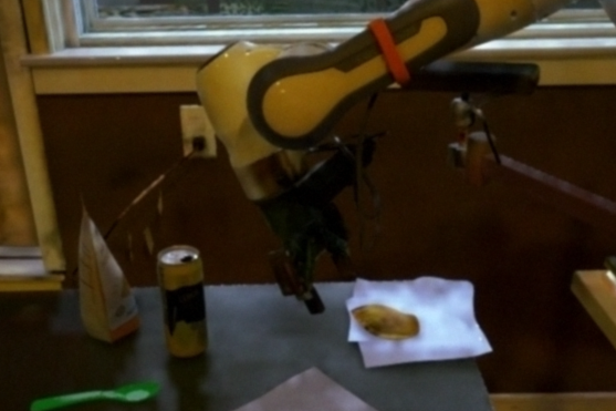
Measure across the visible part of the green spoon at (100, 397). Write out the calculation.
Actual span: about 15.5 cm
Opposite edges: (31, 409), (160, 388)
Span in the image = sqrt((160 - 31)^2 + (409 - 388)^2) = 131 px
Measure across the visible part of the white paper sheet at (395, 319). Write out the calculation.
Actual span: about 17.8 cm
Opposite edges: (350, 324), (473, 311)
Span in the image = sqrt((473 - 350)^2 + (324 - 311)^2) = 124 px
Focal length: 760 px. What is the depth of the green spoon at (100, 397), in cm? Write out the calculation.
Depth = focal length * actual span / span in the image = 760 * 15.5 / 131 = 89.9 cm
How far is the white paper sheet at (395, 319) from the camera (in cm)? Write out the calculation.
Depth = focal length * actual span / span in the image = 760 * 17.8 / 124 = 109.1 cm
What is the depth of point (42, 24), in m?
1.54
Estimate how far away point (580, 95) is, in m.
1.62
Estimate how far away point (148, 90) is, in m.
1.60
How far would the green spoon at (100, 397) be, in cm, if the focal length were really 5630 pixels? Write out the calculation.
Depth = focal length * actual span / span in the image = 5630 * 15.5 / 131 = 666.1 cm
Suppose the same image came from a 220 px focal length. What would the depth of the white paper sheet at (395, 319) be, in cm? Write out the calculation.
Depth = focal length * actual span / span in the image = 220 * 17.8 / 124 = 31.6 cm
